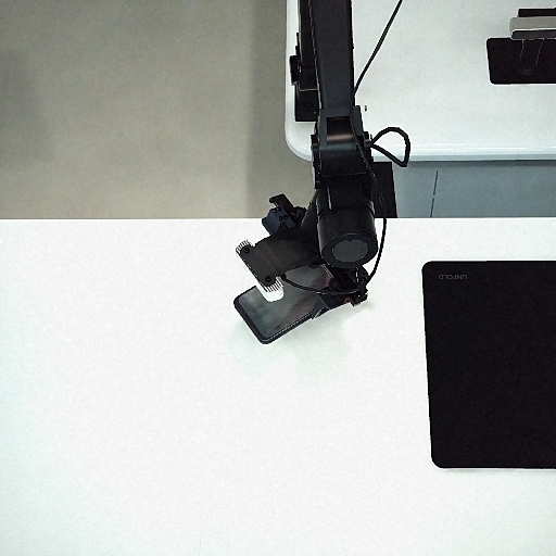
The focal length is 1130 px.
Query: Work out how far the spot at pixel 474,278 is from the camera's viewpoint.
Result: around 4.8 ft
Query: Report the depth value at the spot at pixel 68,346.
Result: around 4.7 ft
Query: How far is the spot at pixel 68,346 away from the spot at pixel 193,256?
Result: around 0.7 ft
